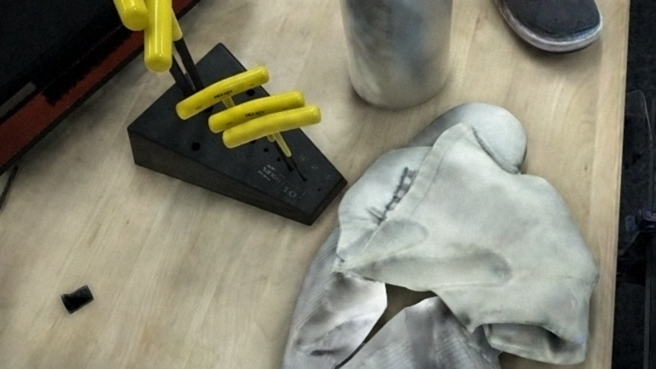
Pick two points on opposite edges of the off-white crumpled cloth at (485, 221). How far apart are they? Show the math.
True span ≈ 20.6 cm
Opposite edges: (374, 162), (598, 281)
Apparent span = √((598 - 374)² + (281 - 162)²) = 254 px
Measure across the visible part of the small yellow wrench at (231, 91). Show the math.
True span ≈ 7.9 cm
Opposite edges: (177, 113), (269, 76)
Apparent span = √((269 - 177)² + (113 - 76)²) = 99 px
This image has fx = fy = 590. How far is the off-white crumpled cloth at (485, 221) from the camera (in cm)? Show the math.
Distance = focal length × true span / apparent span = 590 × 20.6 / 254 = 47.9 cm
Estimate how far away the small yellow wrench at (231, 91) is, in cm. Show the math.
Distance = focal length × true span / apparent span = 590 × 7.9 / 99 = 47.1 cm
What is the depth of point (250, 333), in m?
0.491
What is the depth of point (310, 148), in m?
0.552
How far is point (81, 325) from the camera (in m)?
0.516
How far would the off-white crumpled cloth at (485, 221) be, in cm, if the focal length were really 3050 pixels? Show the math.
Distance = focal length × true span / apparent span = 3050 × 20.6 / 254 = 247.4 cm
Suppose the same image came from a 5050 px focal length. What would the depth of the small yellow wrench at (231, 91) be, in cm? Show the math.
Distance = focal length × true span / apparent span = 5050 × 7.9 / 99 = 403.0 cm
